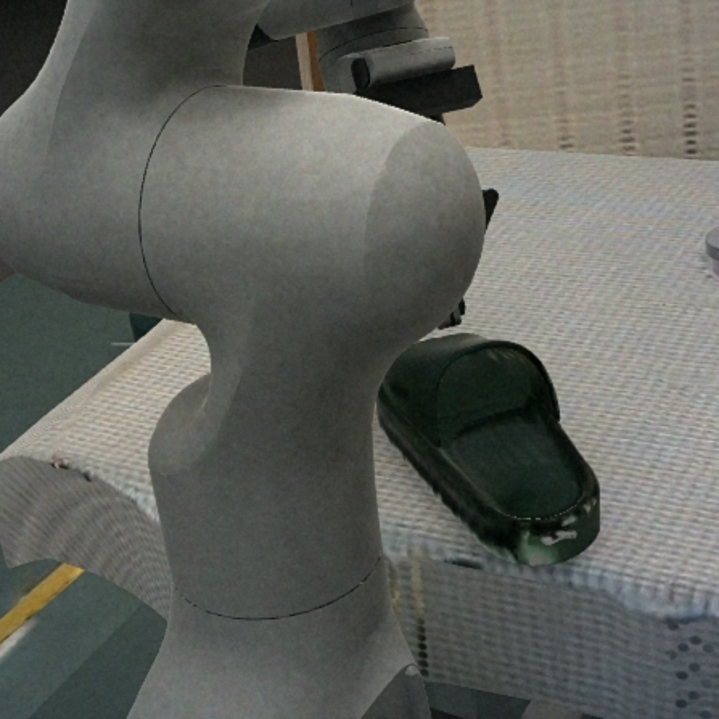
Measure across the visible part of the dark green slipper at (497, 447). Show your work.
Actual size ≈ 11.5 cm
Opposite edges: (438, 498), (556, 397)
Apparent size = √((556 - 438)² + (498 - 397)²) = 155 px
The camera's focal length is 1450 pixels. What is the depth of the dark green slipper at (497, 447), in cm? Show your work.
Distance = focal length · actual size / apparent size = 1450 · 11.5 / 155 = 107.6 cm
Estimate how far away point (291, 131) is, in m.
0.590
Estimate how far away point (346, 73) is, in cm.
106.8
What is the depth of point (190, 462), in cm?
66.8
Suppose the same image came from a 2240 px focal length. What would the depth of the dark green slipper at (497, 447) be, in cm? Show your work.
Distance = focal length · actual size / apparent size = 2240 · 11.5 / 155 = 166.2 cm
